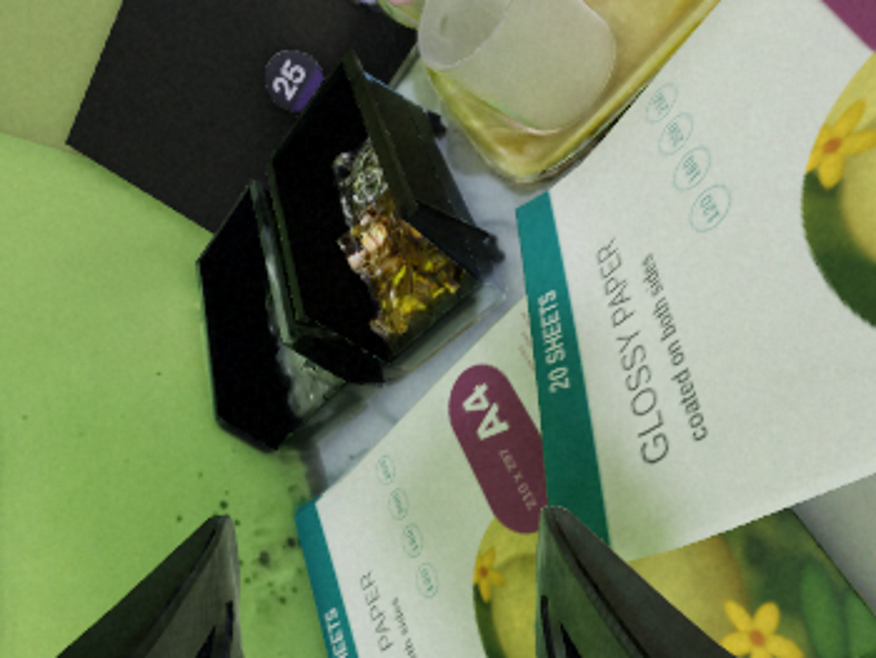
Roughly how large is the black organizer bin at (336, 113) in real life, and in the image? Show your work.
Physical size ≈ 22.9 cm
Edge pixels: (305, 107), (432, 352)
Size in the image = √((432 − 305)² + (352 − 107)²) = 276 px
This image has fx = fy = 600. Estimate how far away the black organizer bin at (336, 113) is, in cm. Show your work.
Depth = focal length × physical size / size in the image = 600 × 22.9 / 276 = 49.8 cm
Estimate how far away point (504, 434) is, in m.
0.366
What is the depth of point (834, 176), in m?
0.198
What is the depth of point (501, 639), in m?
0.338
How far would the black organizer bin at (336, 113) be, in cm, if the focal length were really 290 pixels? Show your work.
Depth = focal length × physical size / size in the image = 290 × 22.9 / 276 = 24.1 cm
